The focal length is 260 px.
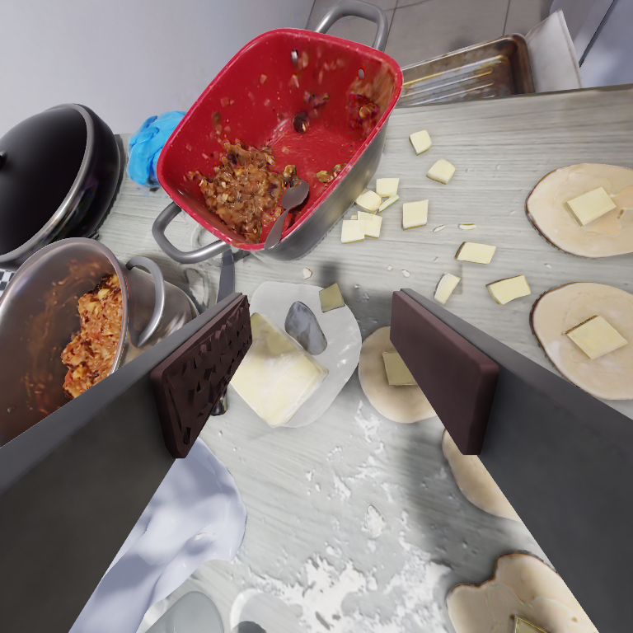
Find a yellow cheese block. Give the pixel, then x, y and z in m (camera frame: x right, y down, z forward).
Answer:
(307, 355), at (-0.010, 0.044, 0.289)

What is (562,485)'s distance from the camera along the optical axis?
0.031 metres

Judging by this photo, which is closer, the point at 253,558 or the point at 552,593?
the point at 552,593

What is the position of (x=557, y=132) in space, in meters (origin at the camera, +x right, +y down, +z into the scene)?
(0.266, -0.203, 0.282)

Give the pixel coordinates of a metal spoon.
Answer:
(289,195)

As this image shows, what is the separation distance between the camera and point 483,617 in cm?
20.9

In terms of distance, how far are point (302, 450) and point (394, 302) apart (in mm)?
255

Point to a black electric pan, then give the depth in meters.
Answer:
[77,224], 0.456 meters

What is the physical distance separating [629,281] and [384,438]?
27.0cm

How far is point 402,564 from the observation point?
0.238 meters

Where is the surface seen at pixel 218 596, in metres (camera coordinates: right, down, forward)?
(-0.108, 0.307, 0.281)

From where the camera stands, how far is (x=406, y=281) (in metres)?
0.295

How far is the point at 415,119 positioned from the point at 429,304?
1.265 feet

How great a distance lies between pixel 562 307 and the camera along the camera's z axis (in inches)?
9.44

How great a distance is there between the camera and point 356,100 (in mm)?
309

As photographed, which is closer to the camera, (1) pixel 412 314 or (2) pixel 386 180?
(1) pixel 412 314

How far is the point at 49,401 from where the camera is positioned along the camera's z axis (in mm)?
338

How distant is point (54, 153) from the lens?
1.464 ft

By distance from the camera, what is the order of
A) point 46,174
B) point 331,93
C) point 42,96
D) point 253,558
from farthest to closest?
1. point 42,96
2. point 46,174
3. point 331,93
4. point 253,558

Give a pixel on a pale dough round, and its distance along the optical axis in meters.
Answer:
(563, 302), 0.241 meters

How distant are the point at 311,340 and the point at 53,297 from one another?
0.357m
